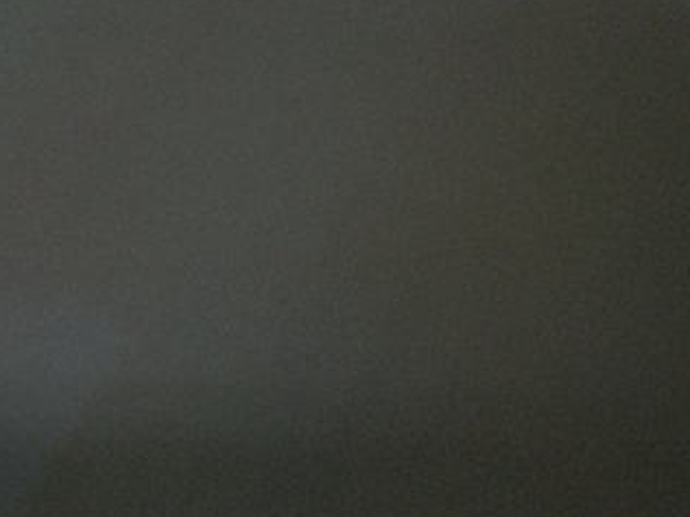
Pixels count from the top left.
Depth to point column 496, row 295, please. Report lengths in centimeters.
The camera is 5.3 cm from point column 496, row 295.
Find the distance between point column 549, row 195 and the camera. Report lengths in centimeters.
Its depth is about 5.3 cm.
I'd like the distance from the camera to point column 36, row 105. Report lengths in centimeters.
About 5.3 cm from the camera.
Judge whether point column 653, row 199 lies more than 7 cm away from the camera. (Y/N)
N.
